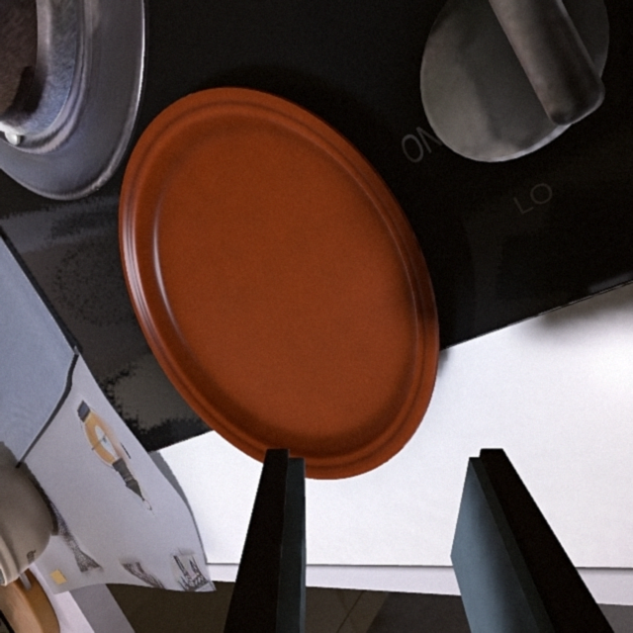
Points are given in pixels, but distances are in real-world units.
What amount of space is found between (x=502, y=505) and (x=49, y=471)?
0.49m

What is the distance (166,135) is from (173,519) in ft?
0.89

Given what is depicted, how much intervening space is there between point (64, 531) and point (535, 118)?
1.930ft

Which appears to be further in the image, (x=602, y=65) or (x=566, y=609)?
(x=602, y=65)

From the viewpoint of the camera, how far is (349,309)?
0.16m

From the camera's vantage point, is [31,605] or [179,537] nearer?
[179,537]

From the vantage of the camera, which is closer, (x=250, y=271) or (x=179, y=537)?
(x=250, y=271)

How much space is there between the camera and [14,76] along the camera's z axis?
19.4 centimetres

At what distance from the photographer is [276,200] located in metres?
0.16

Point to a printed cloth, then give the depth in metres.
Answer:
(86, 496), 0.426 metres

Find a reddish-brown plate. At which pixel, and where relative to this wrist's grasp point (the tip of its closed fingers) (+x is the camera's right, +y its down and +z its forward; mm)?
(288, 340), offset (-24, -29, 90)

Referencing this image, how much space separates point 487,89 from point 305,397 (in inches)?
5.08

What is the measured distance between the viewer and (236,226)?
17.8 centimetres

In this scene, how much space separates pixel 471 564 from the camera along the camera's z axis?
87 mm

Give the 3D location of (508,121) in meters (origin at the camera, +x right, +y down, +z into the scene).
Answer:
(0.040, -0.041, 0.099)

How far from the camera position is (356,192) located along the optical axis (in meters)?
0.14

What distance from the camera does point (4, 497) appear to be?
474 mm

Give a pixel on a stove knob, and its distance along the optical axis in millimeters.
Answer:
(532, 50), 83 millimeters

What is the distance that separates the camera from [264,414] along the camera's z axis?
0.695 ft

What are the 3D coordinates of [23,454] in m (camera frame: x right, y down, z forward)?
(-0.297, 0.140, 0.480)
